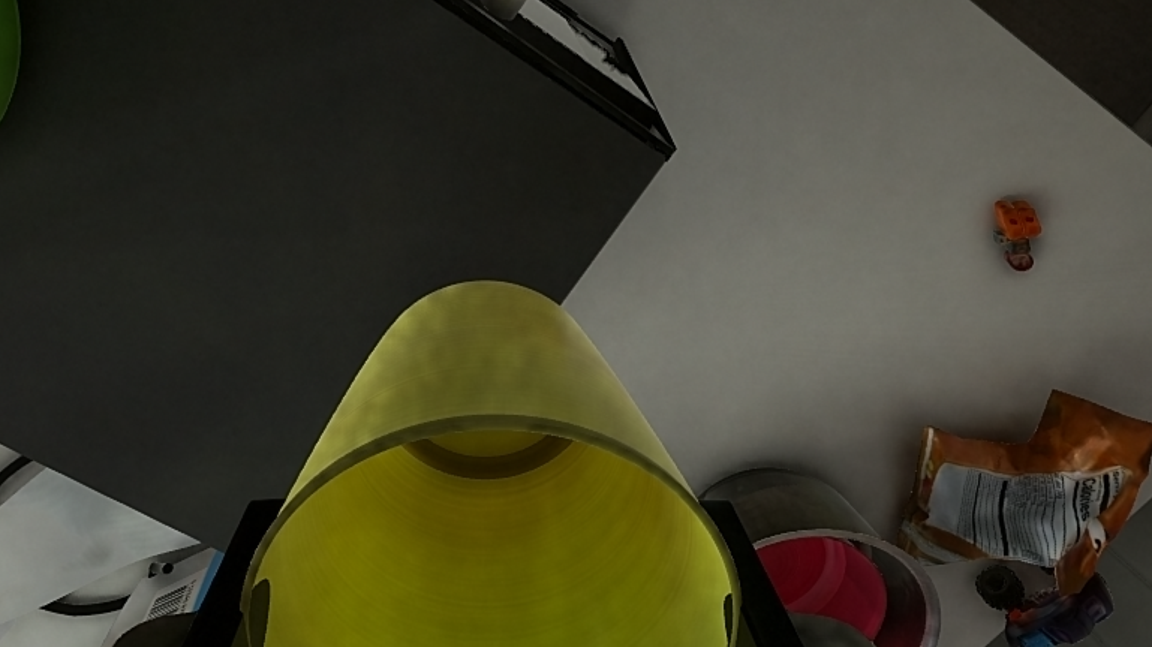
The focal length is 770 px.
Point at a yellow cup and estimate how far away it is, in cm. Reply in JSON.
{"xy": [480, 494], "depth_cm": 19.8}
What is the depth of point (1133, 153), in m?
0.43
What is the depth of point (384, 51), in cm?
21.6
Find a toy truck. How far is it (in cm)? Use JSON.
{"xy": [1034, 631], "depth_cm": 49.8}
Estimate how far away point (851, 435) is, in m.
0.49
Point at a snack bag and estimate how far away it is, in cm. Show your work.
Pixel: (987, 484)
Endpoints: (1010, 559), (1052, 389)
Apparent span = sqrt((1052 - 1010)^2 + (559 - 389)^2) = 175 px
Physical span ≈ 10.4 cm
Distance from the camera = focal length * physical span / apparent span = 770 * 10.4 / 175 = 45.8 cm
